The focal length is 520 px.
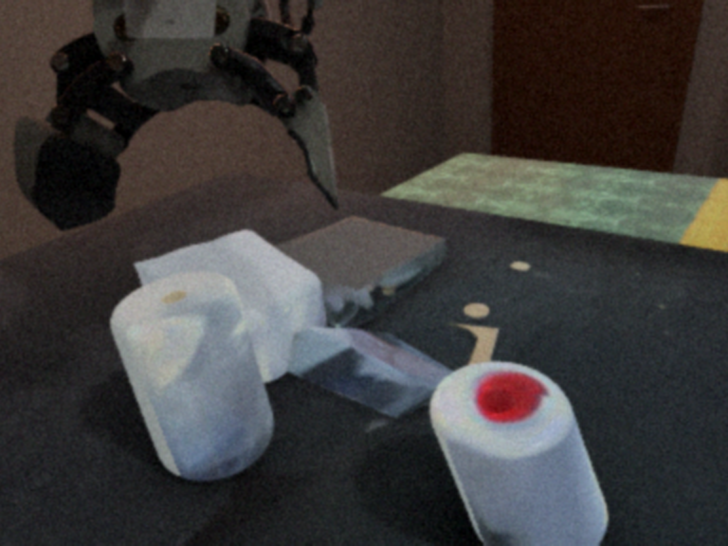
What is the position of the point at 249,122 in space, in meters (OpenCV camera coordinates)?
(-0.444, -0.588, 2.055)

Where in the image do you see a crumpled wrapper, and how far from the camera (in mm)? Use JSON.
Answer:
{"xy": [370, 382], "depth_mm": 289}

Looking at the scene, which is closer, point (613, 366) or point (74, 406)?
point (613, 366)

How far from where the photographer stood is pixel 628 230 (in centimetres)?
87.0

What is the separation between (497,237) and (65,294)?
371 mm

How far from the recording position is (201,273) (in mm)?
278

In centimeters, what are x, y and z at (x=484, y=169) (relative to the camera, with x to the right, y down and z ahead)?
(29.0, -24.8, 123.0)

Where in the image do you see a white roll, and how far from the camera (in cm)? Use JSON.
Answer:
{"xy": [526, 444], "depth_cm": 17.8}

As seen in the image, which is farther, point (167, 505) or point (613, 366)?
point (613, 366)

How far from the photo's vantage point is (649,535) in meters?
0.204

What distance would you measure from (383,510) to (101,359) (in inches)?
9.01

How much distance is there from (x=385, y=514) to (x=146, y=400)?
0.395ft

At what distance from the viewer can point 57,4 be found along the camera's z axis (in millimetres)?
1458

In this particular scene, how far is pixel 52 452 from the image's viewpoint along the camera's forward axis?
0.937 ft

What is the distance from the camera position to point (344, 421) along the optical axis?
280 millimetres

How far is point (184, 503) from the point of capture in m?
0.246

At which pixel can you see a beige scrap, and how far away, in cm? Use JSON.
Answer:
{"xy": [482, 334], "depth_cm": 33.2}

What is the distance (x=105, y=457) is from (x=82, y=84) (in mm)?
183

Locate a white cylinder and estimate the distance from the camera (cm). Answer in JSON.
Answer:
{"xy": [179, 353], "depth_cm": 23.5}

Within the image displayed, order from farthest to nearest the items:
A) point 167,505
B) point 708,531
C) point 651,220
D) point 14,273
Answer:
point 651,220, point 14,273, point 167,505, point 708,531

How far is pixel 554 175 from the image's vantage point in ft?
3.770
